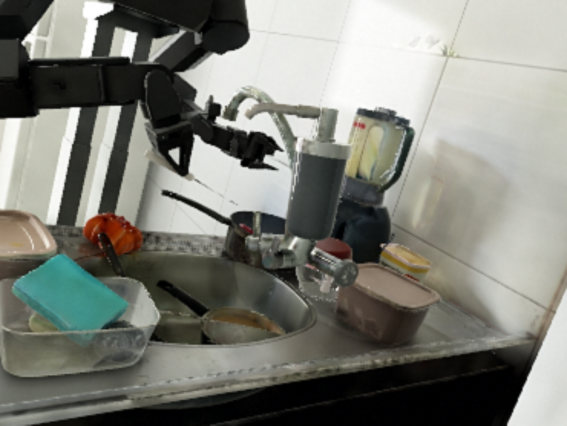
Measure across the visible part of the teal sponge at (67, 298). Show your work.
Physical span ~ 7.2 cm
Endpoints: (50, 322), (88, 273)
Apparent span = sqrt((88 - 50)**2 + (322 - 273)**2) = 62 px
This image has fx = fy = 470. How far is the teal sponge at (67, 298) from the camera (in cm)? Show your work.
Distance from the camera = focal length * physical span / apparent span = 470 * 7.2 / 62 = 54.6 cm
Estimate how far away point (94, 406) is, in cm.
43.0
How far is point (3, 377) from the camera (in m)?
0.489
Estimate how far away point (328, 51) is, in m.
1.593
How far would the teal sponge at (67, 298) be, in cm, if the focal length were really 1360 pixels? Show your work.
Distance from the camera = focal length * physical span / apparent span = 1360 * 7.2 / 62 = 157.9 cm
